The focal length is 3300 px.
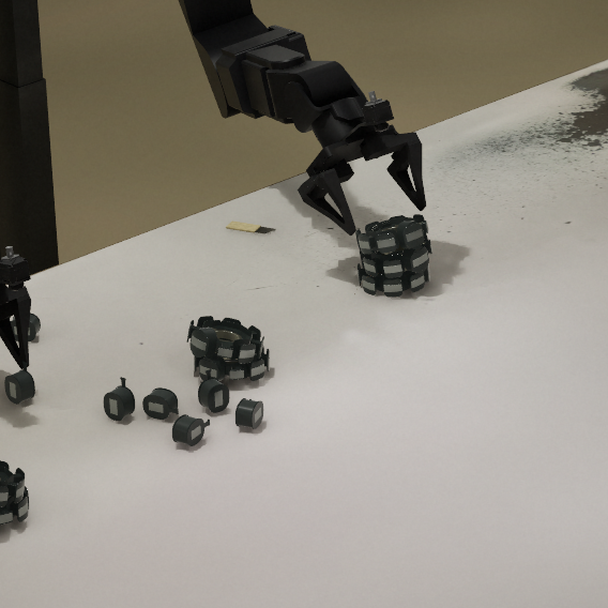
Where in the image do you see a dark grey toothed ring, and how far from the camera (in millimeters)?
(412, 238), 3848 millimeters

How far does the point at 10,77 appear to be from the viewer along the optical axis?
4.33m

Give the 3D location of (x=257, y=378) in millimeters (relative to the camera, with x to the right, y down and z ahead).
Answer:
(-52, 83, 3685)

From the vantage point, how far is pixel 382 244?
12.617 feet

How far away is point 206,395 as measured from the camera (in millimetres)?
3616

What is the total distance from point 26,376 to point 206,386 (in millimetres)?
203

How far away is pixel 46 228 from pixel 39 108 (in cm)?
17.3

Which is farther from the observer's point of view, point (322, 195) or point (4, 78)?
point (4, 78)

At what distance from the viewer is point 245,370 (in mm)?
3689

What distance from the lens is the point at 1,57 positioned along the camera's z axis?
4.34m

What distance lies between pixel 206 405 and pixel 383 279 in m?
0.36

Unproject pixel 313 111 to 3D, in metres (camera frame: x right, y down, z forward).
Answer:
(0.011, -0.226, 3.884)

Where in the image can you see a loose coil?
(186, 426)

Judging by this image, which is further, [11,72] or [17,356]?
[11,72]

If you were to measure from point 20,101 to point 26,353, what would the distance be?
757 mm

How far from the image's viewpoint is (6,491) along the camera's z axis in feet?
11.09

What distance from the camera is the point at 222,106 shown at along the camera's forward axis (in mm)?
4212

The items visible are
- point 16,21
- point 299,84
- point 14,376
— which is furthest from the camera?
point 16,21

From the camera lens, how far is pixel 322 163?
3.89m
